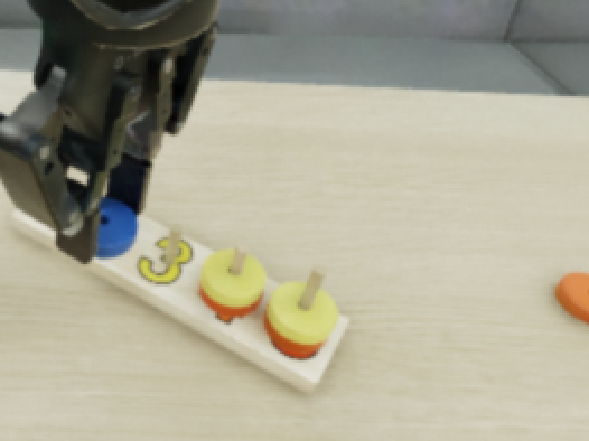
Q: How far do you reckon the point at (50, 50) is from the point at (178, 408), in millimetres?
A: 199
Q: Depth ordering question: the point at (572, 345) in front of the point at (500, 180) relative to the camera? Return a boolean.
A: true
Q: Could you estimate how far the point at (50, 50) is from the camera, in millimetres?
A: 201
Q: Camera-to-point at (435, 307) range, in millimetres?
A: 422
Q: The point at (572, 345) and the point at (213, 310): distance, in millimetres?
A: 218
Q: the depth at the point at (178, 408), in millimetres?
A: 316
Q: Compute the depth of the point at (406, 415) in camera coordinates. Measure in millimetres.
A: 357
